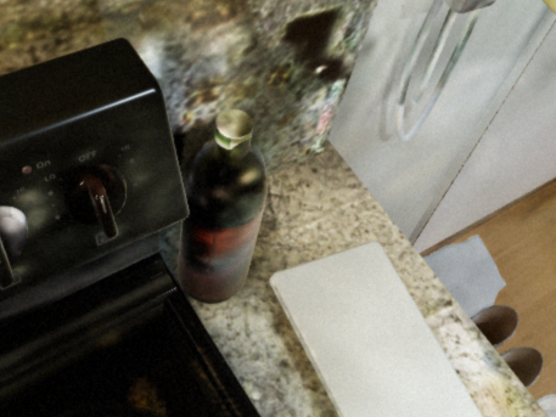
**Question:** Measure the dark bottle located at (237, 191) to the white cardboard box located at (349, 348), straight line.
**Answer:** 7.9 inches.

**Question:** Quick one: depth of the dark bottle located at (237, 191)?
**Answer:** 24.4 inches.

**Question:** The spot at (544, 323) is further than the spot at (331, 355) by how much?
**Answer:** 44.0 inches.

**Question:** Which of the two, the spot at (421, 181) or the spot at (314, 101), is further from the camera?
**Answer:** The spot at (421, 181).

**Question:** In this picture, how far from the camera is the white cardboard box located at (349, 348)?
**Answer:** 27.6 inches.

